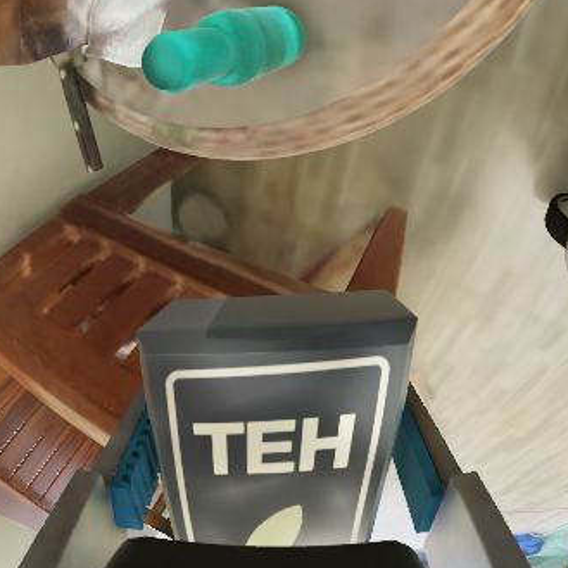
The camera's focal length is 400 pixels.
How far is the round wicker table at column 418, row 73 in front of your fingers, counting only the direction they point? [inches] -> ~6 in.
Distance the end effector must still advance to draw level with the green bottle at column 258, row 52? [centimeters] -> ~11 cm.
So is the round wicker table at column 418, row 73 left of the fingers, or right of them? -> Right.
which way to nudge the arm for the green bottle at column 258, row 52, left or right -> Left.
